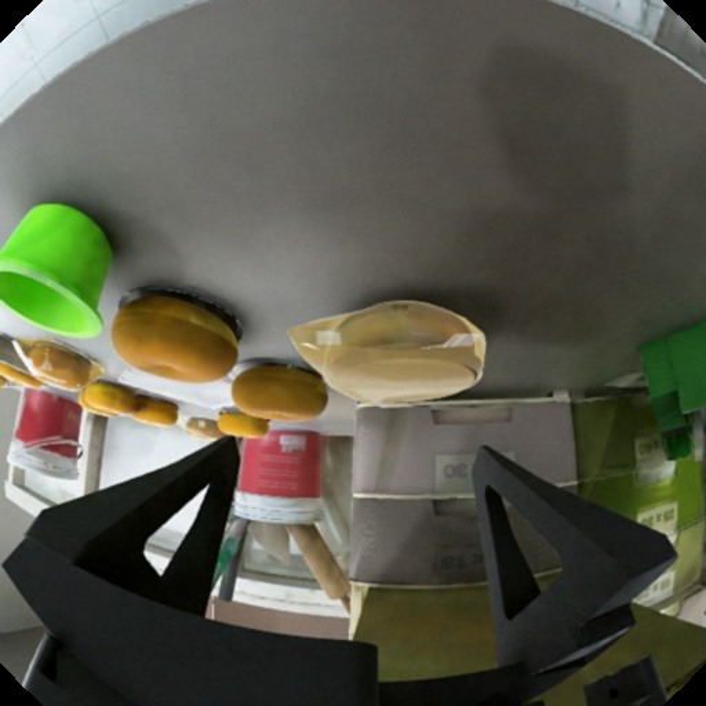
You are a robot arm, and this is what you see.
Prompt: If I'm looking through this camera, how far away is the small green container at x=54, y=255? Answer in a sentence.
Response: The z-distance from the camera to the small green container at x=54, y=255 is 82 mm.

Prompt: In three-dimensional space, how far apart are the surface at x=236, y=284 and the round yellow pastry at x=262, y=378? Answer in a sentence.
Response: Taking depth into account, the surface at x=236, y=284 and the round yellow pastry at x=262, y=378 are 106 mm apart.

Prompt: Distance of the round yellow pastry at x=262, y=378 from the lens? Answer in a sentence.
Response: From the lens, the round yellow pastry at x=262, y=378 is about 246 mm away.

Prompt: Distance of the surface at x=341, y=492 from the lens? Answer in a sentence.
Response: From where the picture was taken, the surface at x=341, y=492 is about 681 mm away.

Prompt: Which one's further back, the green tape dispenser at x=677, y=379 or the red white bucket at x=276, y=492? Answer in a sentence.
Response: Of the green tape dispenser at x=677, y=379 and the red white bucket at x=276, y=492, the camera is farther from the red white bucket.

